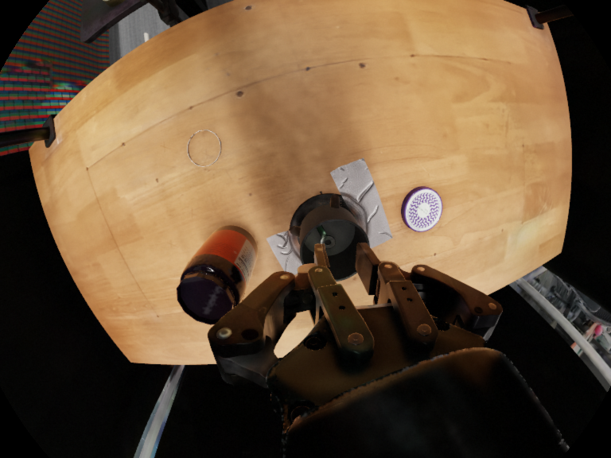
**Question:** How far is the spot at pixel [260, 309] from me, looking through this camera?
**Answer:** 3.6in.

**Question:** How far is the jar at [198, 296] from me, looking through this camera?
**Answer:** 8.4in.

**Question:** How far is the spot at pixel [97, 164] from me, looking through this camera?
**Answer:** 10.8in.

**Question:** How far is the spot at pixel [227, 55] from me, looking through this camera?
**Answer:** 9.3in.

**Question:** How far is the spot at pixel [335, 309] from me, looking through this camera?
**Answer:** 3.4in.

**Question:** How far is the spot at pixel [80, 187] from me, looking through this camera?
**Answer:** 11.2in.

